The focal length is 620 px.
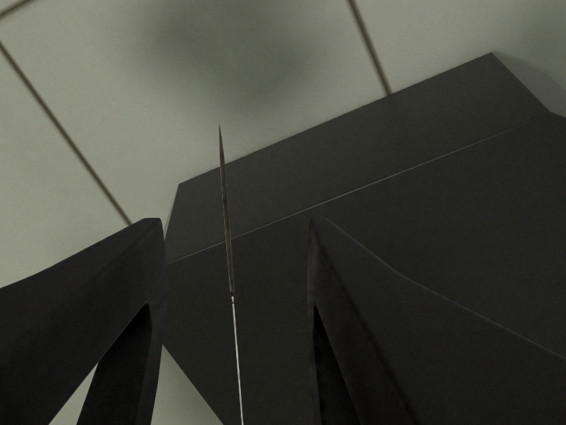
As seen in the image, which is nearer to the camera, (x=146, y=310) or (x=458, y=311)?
(x=458, y=311)

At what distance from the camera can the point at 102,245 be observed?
78 millimetres

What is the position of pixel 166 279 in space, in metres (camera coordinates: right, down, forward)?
(-0.019, 0.011, 0.102)

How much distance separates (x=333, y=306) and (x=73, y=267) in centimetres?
2.9

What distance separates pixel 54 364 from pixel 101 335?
1.3 centimetres

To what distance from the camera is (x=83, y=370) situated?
0.062 metres

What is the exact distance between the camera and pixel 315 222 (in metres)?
0.093

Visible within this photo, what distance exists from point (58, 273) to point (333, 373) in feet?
0.132

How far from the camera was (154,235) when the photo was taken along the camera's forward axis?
0.302 ft

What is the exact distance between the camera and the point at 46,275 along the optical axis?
6.5 cm

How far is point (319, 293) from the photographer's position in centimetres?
8.0

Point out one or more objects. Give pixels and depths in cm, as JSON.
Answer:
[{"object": "sewing needle", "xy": [222, 161], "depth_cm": 10.3}]

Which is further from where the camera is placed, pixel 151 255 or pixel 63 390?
pixel 151 255

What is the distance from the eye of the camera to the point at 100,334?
6.7cm

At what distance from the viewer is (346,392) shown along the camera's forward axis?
0.084 m

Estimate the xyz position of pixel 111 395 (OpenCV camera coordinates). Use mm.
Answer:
(-23, 25, 83)

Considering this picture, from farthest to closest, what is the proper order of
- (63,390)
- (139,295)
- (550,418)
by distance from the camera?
(139,295), (63,390), (550,418)

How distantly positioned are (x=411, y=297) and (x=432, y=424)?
0.91 inches
